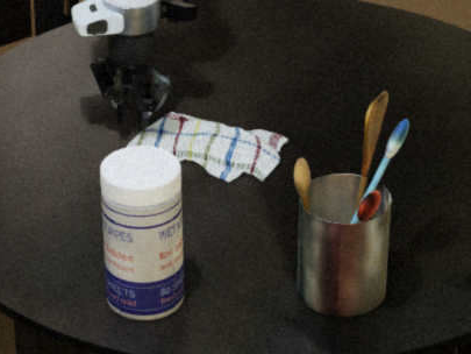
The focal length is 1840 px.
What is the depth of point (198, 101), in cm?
298.3
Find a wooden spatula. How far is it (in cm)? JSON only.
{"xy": [376, 121], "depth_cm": 245.9}
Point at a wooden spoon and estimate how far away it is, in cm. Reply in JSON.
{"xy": [301, 189], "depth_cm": 243.9}
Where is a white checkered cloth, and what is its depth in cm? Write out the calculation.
Pixel: (261, 156)
Edges: (138, 134), (279, 162)
Size in the image = √((279 - 138)² + (162 - 134)²) = 144 px
True size ≈ 22.7 cm
Depth = focal length · true size / size in the image = 1840 · 22.7 / 144 = 290.1 cm
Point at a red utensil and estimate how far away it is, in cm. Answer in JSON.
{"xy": [365, 211], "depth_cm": 239.0}
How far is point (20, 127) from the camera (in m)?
2.938
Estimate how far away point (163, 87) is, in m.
2.763
